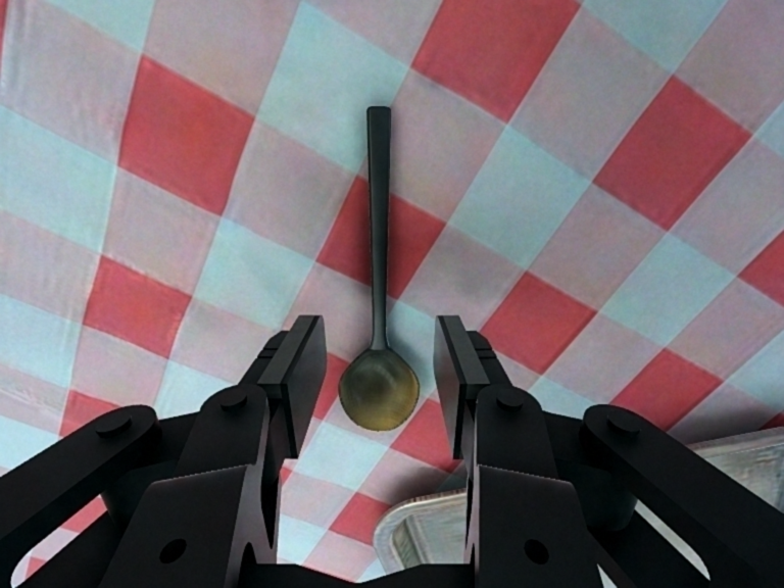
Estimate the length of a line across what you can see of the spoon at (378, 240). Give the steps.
Real span ≈ 13.7 cm
Endpoints: (378, 106), (378, 432)
Span in the image = 432 − 106 = 326 px
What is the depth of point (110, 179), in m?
0.129
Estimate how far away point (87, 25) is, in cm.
11.1
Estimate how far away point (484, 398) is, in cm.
6.6
